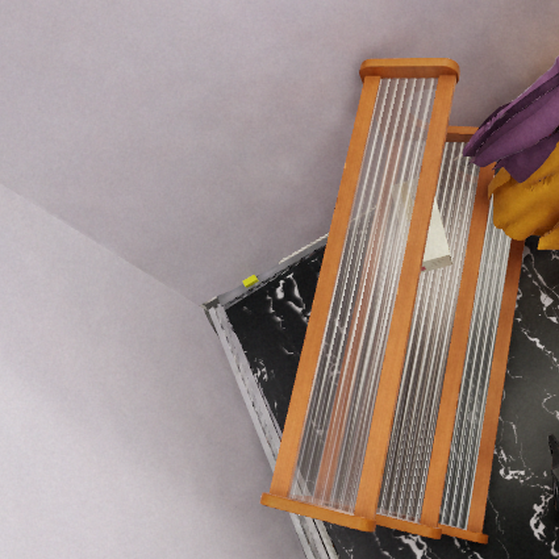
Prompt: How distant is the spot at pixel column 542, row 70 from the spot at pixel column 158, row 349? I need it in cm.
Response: 65.9 cm.

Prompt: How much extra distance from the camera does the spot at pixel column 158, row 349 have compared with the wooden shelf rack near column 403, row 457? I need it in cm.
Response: 11.7 cm.

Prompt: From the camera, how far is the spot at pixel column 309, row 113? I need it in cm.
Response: 78.2 cm.

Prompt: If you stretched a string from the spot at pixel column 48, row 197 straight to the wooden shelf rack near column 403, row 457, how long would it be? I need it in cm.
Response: 49.2 cm.

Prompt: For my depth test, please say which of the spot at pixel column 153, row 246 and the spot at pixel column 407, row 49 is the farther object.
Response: The spot at pixel column 153, row 246.

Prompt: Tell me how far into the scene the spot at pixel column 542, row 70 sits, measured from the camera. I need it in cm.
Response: 90.7 cm.

